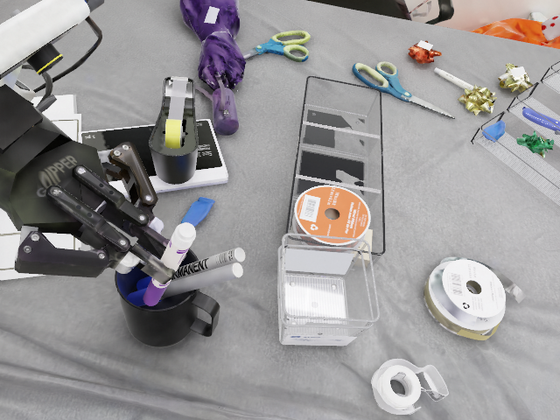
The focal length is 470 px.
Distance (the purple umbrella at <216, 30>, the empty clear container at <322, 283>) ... 51.6 cm.
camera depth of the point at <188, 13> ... 86.3 cm.
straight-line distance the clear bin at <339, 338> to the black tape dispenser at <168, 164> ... 30.1 cm.
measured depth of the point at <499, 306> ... 57.9 cm.
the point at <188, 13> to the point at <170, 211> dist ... 42.5 cm.
